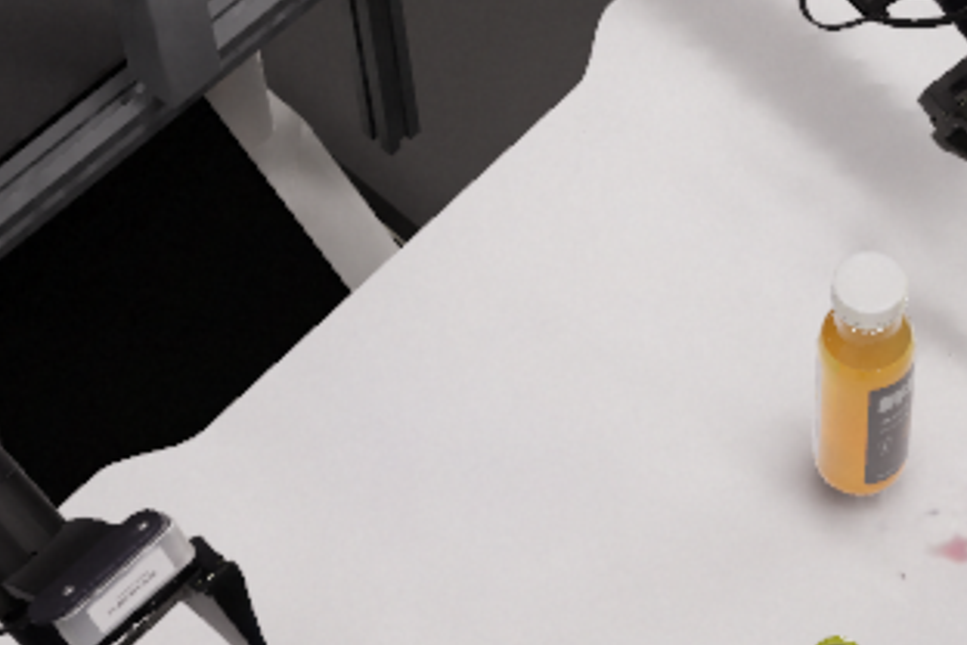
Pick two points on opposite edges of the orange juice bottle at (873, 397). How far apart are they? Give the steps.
True size ≈ 5.3 cm
Endpoints: (815, 393), (913, 400)
Apparent size = √((913 - 815)² + (400 - 393)²) = 98 px
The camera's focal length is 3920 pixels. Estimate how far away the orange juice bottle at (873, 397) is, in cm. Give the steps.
Depth = focal length · true size / apparent size = 3920 · 5.3 / 98 = 212.0 cm
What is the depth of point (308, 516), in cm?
214.3
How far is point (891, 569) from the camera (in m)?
2.14
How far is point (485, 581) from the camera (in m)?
2.13
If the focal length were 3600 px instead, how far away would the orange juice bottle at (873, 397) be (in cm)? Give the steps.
Depth = focal length · true size / apparent size = 3600 · 5.3 / 98 = 194.7 cm
